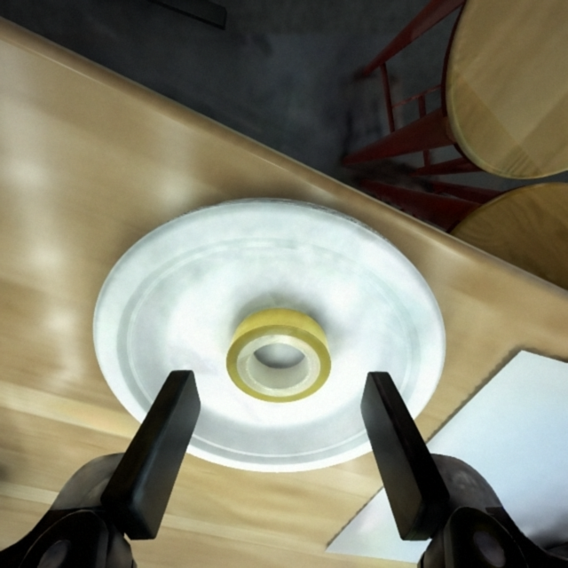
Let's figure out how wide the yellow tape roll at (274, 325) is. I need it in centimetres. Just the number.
4.4
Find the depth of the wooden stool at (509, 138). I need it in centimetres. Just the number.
35.3
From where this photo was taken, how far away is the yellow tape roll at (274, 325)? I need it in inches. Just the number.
3.6
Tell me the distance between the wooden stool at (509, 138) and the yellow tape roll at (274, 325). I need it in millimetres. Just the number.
495
